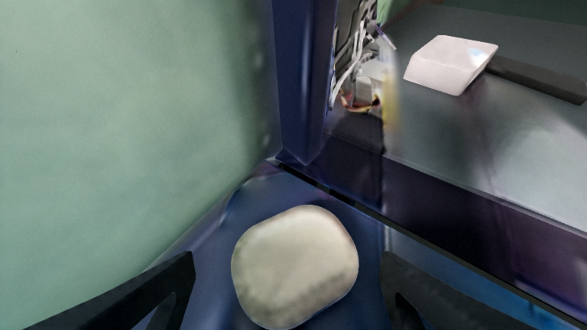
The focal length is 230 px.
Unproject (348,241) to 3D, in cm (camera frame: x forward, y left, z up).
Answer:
(10.8, -2.6, -3.7)

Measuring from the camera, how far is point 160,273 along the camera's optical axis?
0.226 feet

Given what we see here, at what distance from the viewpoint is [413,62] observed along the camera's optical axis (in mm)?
232

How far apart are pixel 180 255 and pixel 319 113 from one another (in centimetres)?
11.2

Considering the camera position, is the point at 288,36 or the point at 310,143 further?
the point at 310,143

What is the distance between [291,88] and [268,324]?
0.121 m

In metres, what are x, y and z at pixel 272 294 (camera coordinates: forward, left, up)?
(0.092, 0.009, -0.053)

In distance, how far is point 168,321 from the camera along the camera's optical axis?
7.4cm

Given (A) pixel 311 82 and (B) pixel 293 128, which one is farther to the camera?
(B) pixel 293 128

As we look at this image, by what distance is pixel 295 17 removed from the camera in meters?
0.106

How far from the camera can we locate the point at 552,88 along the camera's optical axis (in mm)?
220

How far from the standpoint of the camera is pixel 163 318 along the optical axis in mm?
75

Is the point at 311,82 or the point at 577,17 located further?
the point at 577,17

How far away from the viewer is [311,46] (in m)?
0.109

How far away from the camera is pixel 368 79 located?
0.211m

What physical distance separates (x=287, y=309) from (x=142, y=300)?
52 millimetres

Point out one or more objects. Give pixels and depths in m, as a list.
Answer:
- white rectangular block (462, 62): 0.217 m
- dark grey bar (571, 88): 0.216 m
- cream rounded block (322, 257): 0.102 m

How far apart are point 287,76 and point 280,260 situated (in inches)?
3.99
